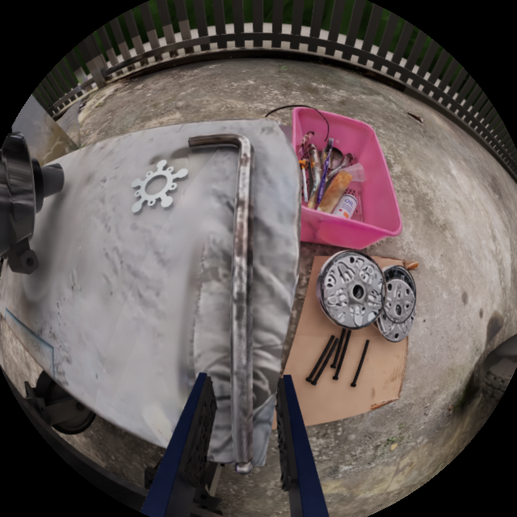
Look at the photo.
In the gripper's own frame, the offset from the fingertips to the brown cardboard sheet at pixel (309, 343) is 101mm to the right, 133mm down and 221mm forward.
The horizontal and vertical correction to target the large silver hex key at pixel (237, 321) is 5mm to the left and 31mm up.
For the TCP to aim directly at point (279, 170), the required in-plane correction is 24mm to the right and 124mm up.
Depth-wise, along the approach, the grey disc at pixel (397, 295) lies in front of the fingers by 212mm.
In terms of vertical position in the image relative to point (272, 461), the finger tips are further up.
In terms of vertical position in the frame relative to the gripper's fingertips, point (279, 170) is further up.
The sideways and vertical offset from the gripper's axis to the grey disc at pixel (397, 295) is 272mm to the right and 43mm down.
